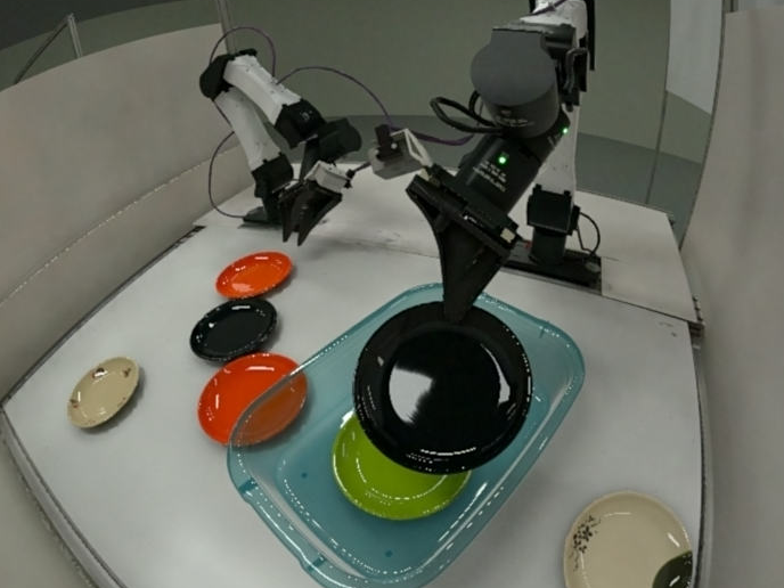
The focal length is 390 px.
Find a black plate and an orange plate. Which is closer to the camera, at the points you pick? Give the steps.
Black plate: pixel (400, 383), depth ~ 33.2 cm
Orange plate: pixel (277, 267), depth ~ 72.3 cm
Depths: 33.2 < 72.3
Closer to the camera: black plate
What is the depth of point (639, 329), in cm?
50.7
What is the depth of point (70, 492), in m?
0.400
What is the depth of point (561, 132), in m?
0.260
